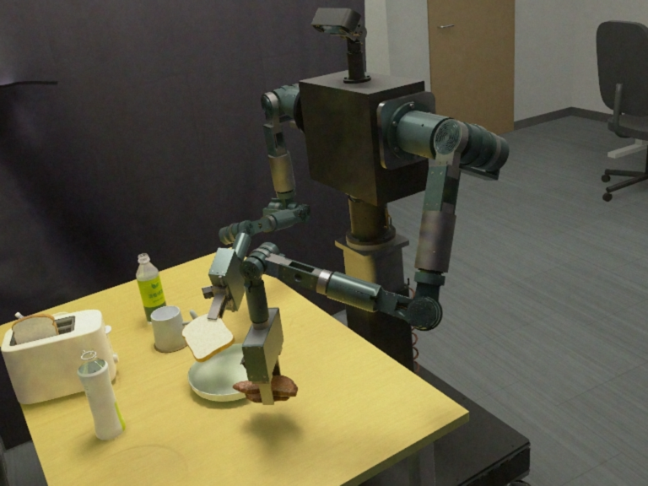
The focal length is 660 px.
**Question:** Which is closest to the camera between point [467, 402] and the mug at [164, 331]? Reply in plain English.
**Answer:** The nearer one is the mug at [164, 331].

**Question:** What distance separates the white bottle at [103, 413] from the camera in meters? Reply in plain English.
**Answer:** Estimated at 1.41 m.

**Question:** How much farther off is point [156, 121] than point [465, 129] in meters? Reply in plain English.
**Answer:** My estimate is 1.22 m.

